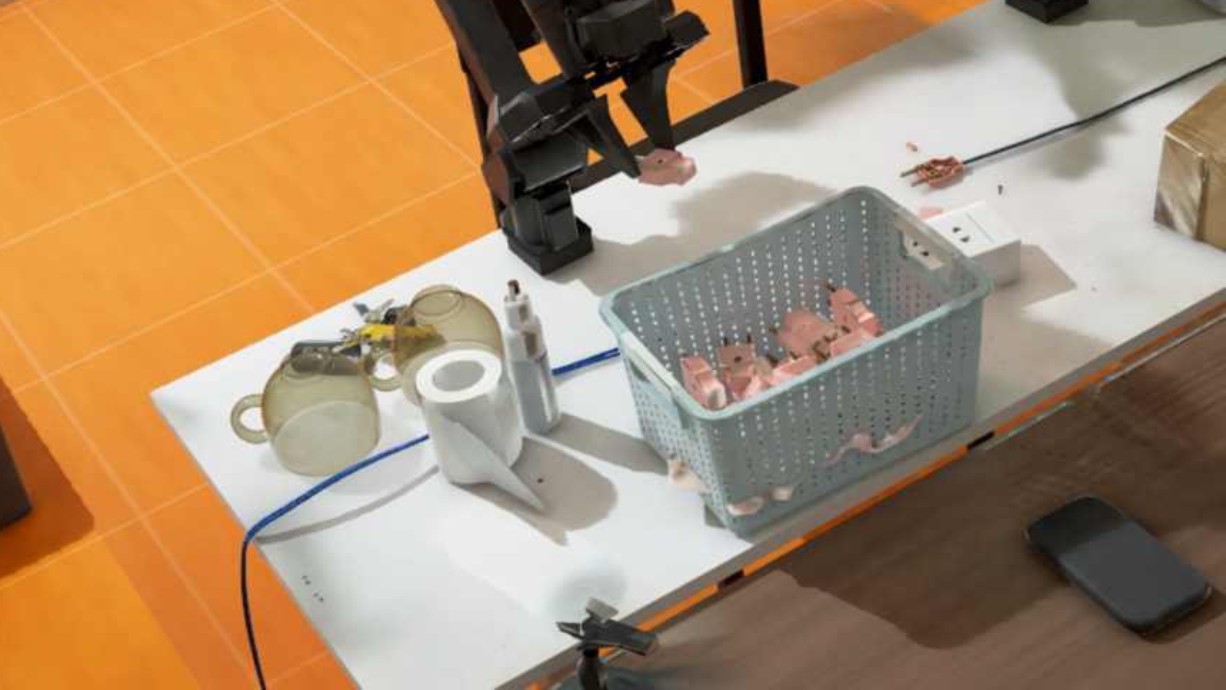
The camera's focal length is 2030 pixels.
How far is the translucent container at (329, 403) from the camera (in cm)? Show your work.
Actual size ≈ 10.5 cm
Edges: (274, 455), (364, 371)
Size in pixels = √((364 − 274)² + (455 − 371)²) = 123 px
Depth = focal length × actual size / size in pixels = 2030 × 10.5 / 123 = 173.3 cm
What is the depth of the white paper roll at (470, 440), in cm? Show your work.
Actual size ≈ 7.4 cm
Edges: (434, 452), (519, 426)
Size in pixels = √((519 − 434)² + (452 − 426)²) = 89 px
Depth = focal length × actual size / size in pixels = 2030 × 7.4 / 89 = 168.8 cm
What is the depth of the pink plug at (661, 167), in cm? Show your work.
Actual size ≈ 4.5 cm
Edges: (640, 169), (695, 165)
Size in pixels = √((695 − 640)² + (169 − 165)²) = 55 px
Depth = focal length × actual size / size in pixels = 2030 × 4.5 / 55 = 166.1 cm
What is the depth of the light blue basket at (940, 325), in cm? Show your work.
Actual size ≈ 30.5 cm
Edges: (640, 429), (991, 276)
Size in pixels = √((991 − 640)² + (429 − 276)²) = 383 px
Depth = focal length × actual size / size in pixels = 2030 × 30.5 / 383 = 161.7 cm
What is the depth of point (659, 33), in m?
1.578
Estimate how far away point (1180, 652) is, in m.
1.435
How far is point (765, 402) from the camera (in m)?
1.493
